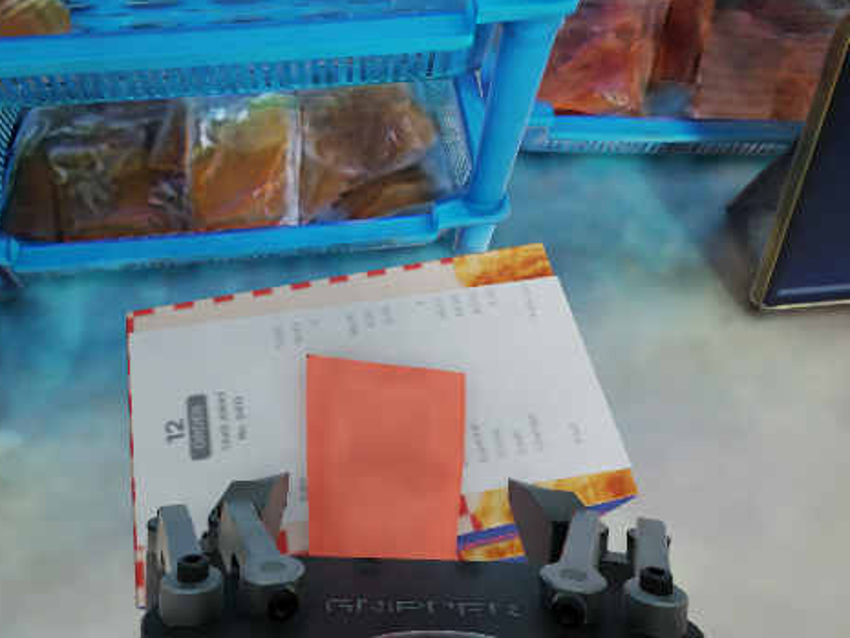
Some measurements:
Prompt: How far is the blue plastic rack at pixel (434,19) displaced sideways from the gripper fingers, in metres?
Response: About 0.015 metres right.

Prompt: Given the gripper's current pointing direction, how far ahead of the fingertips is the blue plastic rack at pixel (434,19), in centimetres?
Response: Looks like 3.2 centimetres.

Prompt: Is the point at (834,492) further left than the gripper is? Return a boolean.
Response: false

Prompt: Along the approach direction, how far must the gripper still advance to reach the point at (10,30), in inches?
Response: I'd say 2.5 inches.

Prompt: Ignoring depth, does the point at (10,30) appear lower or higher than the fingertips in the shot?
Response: The point at (10,30) is higher in the shot.

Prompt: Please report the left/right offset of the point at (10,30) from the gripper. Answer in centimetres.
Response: For the point at (10,30): 16.2 centimetres left.

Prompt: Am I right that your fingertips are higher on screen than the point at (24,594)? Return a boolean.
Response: True.

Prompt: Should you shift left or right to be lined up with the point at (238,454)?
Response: Left, as far as I can tell.

